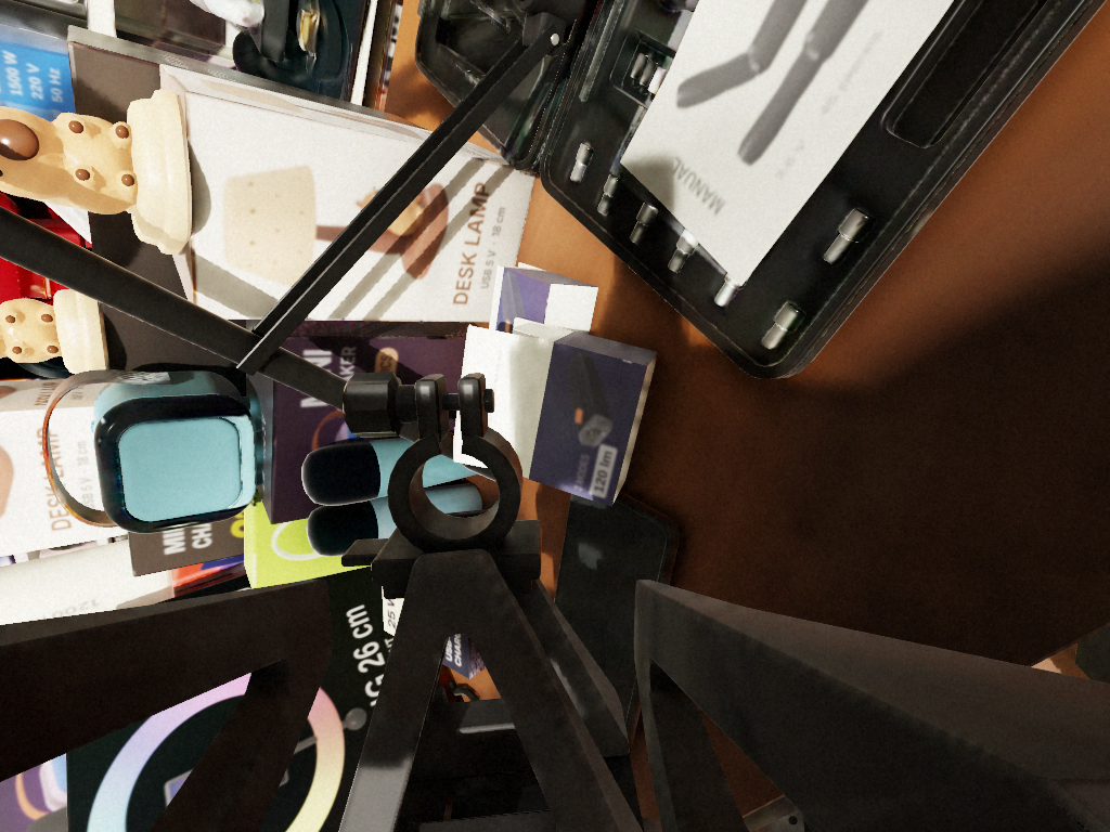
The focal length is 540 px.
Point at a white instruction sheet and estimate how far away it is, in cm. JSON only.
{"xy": [750, 131], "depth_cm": 20.5}
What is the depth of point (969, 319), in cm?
17.4
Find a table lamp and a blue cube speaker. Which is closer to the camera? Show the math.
Table lamp: pixel (162, 202), depth ~ 23.4 cm
Blue cube speaker: pixel (197, 477), depth ~ 33.2 cm
Comparison: 23.4 < 33.2
Closer: table lamp
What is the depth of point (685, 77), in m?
0.224
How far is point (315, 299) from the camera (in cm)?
24.4
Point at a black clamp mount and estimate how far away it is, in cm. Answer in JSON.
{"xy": [418, 521], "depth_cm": 11.1}
